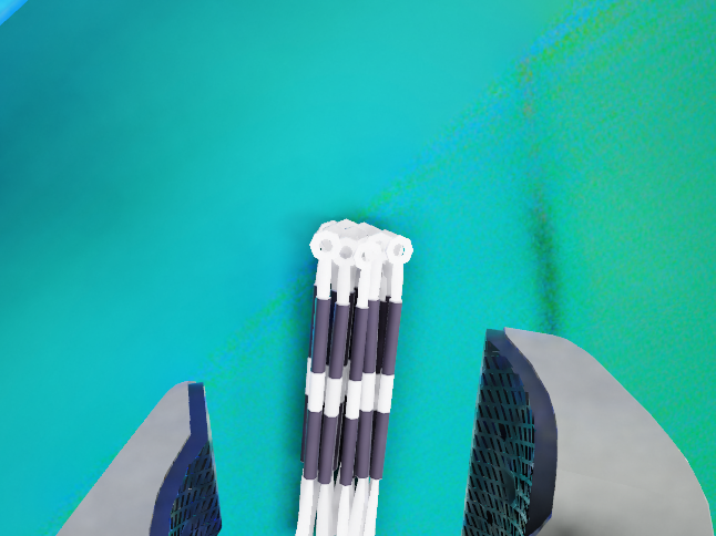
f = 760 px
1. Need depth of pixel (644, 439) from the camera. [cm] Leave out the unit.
8.6
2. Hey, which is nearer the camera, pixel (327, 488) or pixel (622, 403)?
pixel (622, 403)
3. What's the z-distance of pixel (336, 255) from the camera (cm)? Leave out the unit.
21.2
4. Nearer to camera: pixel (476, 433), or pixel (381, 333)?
pixel (476, 433)
